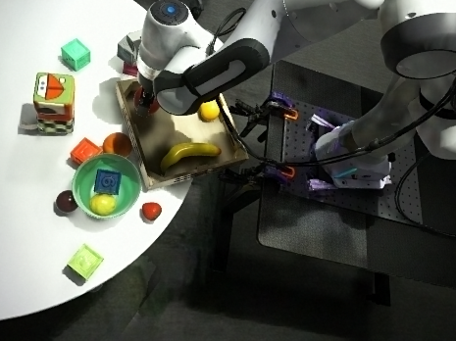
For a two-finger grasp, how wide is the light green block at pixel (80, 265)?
around 5.6 cm
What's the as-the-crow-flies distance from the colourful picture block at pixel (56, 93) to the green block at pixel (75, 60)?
around 19.7 cm
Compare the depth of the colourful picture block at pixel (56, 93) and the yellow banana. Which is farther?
the yellow banana
